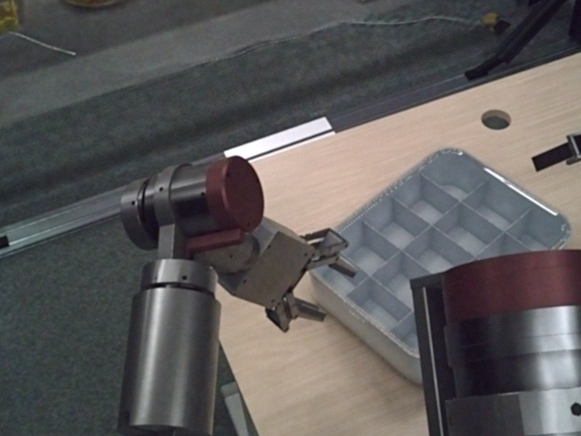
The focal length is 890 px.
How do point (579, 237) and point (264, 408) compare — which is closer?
point (264, 408)

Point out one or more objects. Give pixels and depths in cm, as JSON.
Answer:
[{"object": "compartment box", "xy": [412, 368], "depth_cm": 111.4}]

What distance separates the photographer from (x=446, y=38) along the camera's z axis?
2535 mm

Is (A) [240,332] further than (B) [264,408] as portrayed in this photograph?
Yes

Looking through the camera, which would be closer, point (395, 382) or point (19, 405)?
point (395, 382)

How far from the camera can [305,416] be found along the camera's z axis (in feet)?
3.710

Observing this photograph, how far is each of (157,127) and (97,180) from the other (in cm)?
22.9

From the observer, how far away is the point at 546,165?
114.8 cm

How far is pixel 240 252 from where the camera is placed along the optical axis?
85.8cm

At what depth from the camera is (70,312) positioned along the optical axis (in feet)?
6.566

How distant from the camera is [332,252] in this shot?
39.56 inches

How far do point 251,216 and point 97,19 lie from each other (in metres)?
2.134

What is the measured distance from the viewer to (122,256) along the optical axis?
2.096m

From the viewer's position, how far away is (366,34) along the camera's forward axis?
101.25 inches

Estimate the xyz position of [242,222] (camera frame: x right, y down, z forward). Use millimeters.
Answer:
(-39, 4, 723)

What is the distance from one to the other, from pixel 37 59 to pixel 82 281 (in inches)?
33.85

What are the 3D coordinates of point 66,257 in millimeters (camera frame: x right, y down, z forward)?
(-529, 94, 2105)

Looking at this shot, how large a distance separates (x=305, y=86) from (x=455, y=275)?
1980mm
